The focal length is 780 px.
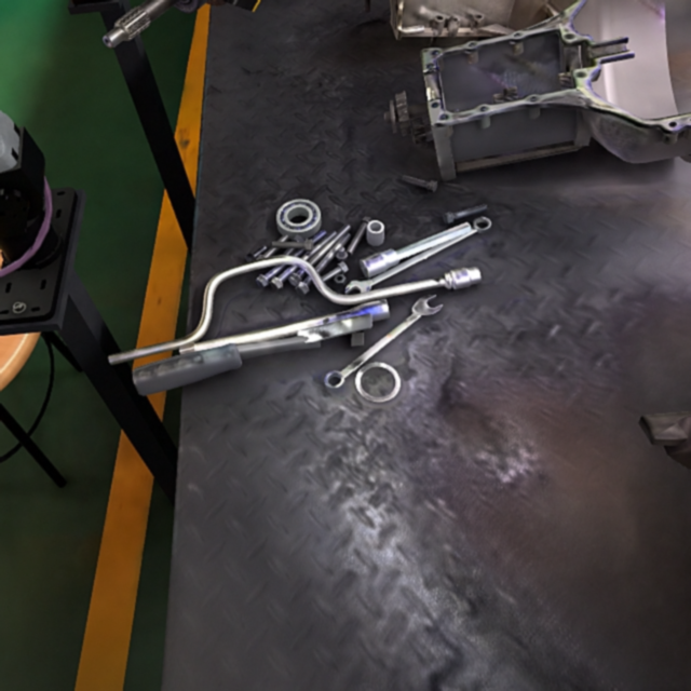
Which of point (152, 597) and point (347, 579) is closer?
point (347, 579)

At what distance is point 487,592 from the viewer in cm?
65.4

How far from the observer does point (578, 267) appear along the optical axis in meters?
0.844

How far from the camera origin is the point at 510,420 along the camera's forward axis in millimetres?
745

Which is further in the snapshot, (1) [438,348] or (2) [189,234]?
(2) [189,234]

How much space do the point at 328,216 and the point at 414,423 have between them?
294 millimetres

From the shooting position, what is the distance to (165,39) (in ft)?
7.758

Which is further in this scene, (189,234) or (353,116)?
(189,234)

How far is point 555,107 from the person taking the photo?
32.36 inches

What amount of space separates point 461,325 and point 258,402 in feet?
0.735

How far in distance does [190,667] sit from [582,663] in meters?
0.315

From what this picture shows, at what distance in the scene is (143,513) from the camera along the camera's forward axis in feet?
4.802

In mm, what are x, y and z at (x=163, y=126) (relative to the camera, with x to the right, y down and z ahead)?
(-352, -423, 1510)

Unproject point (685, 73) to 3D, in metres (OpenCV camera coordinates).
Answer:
(0.439, -0.351, 1.009)

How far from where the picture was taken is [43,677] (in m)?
1.306

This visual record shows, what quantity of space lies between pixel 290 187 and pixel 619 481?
1.668 ft

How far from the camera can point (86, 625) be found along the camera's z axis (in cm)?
135.0
